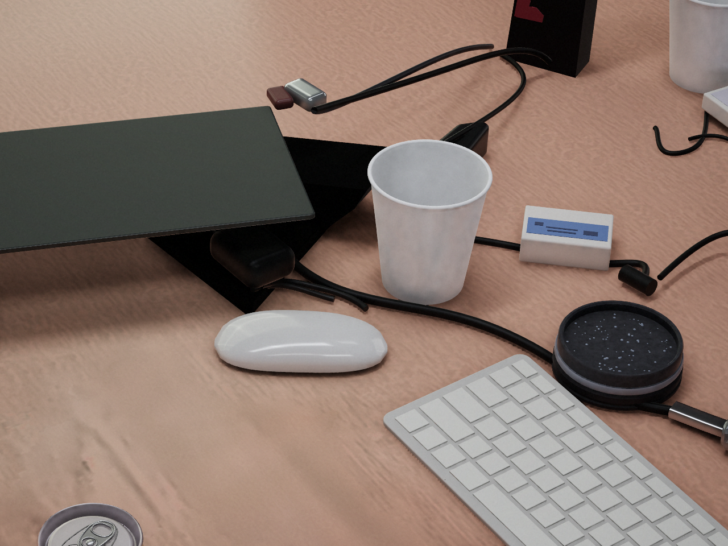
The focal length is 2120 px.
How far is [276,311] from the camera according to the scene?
1.383m

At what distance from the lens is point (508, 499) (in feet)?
4.141

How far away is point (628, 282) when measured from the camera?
56.78 inches

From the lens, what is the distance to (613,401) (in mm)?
1337

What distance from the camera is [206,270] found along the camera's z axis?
1.429 metres

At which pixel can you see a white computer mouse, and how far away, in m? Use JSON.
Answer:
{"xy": [294, 338], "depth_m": 1.358}

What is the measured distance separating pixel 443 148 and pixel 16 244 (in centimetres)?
29.5

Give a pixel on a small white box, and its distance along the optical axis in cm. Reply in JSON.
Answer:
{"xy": [559, 229], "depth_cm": 146.7}

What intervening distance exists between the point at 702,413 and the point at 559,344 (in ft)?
0.328

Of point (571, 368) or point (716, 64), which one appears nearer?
point (571, 368)

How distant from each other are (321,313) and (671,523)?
277mm

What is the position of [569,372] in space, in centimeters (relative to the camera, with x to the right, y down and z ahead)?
(13.0, 6.3, 134.6)

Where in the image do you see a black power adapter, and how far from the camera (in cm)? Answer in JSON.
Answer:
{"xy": [247, 249], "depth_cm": 141.0}

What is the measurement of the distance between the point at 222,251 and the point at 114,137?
11.1 cm

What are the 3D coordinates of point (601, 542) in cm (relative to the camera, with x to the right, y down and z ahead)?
(13.8, 15.6, 123.3)

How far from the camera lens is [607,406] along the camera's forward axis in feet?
4.396

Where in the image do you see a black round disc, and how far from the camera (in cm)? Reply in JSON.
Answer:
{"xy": [617, 347], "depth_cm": 136.1}

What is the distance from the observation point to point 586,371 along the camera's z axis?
4.379 ft

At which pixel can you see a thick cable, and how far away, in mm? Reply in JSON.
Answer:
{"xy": [475, 321], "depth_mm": 1402}

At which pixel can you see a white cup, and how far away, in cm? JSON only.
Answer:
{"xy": [408, 201], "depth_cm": 144.6}

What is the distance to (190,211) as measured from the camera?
137.5 cm

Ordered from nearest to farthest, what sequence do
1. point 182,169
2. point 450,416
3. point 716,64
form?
point 450,416 → point 182,169 → point 716,64

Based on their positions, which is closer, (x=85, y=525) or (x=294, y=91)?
(x=85, y=525)
